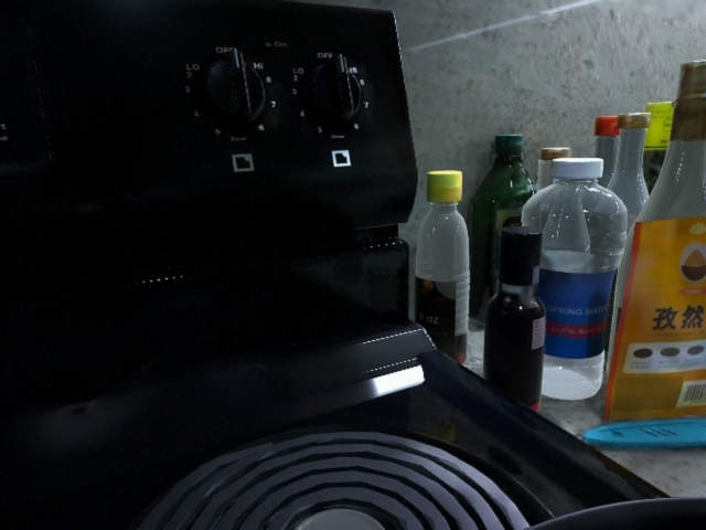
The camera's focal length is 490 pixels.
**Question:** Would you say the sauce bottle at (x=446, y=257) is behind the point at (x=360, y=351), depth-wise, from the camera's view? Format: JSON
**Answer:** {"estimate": true}

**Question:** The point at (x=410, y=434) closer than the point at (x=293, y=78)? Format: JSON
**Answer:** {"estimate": true}

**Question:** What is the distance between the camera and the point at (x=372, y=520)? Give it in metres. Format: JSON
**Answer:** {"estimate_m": 0.236}

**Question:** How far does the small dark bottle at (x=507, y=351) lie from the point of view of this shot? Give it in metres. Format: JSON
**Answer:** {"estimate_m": 0.402}

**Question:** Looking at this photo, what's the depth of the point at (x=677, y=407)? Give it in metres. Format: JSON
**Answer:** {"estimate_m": 0.412}

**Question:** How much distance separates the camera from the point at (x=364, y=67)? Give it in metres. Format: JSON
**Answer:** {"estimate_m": 0.390}

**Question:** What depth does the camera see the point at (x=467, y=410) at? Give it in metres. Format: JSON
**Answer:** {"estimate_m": 0.343}

